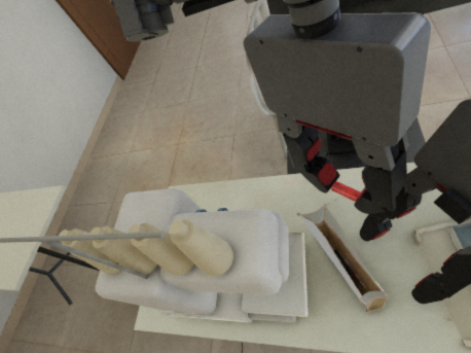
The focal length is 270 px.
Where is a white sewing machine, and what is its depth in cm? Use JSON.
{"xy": [253, 277], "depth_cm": 35.2}
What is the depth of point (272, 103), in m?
0.37
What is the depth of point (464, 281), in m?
0.39
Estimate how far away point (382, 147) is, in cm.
28.9
